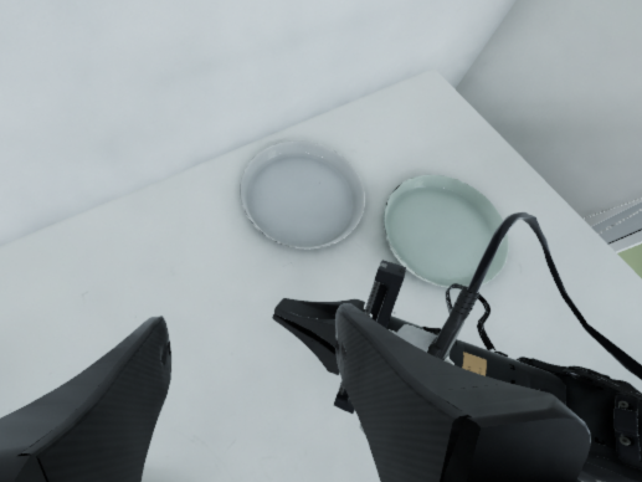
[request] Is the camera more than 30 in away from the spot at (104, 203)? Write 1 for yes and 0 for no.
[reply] 0
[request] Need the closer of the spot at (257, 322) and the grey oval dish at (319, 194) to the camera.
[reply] The spot at (257, 322).
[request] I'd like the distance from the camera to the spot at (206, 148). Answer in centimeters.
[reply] 49.6 cm.
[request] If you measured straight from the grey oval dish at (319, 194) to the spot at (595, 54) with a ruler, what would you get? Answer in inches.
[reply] 20.1 in.
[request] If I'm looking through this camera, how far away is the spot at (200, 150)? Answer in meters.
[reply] 0.492 m.
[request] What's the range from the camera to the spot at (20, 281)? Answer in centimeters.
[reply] 38.3 cm.
